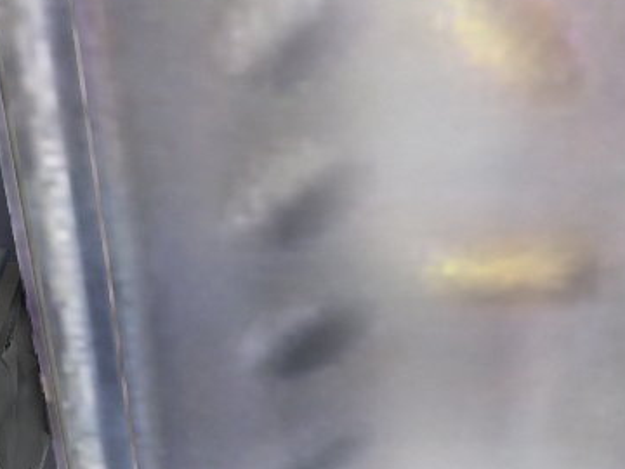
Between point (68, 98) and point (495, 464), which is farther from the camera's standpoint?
point (495, 464)

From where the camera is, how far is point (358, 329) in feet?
0.46

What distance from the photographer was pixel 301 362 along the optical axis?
0.14 meters

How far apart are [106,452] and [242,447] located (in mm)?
16

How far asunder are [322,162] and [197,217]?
0.048 feet

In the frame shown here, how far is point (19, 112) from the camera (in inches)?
5.03

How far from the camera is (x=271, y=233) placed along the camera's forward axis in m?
0.13

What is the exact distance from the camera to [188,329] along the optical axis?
0.463 feet

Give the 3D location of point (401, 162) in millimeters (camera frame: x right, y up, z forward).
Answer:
(9, 7, 128)

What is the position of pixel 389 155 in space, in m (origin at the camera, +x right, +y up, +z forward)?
(0.008, 0.008, 0.128)

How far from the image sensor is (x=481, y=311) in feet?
0.45

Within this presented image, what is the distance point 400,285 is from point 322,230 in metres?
0.01

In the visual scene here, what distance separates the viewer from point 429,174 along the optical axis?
0.13 metres

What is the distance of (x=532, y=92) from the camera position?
0.12 meters

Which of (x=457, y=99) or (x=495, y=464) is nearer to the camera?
(x=457, y=99)

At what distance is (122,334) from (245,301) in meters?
0.01

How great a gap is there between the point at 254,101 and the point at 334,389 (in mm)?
37

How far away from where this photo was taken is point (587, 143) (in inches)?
4.96

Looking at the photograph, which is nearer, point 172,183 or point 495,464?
point 172,183

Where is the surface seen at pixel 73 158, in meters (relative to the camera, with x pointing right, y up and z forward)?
(-0.024, 0.008, 0.130)
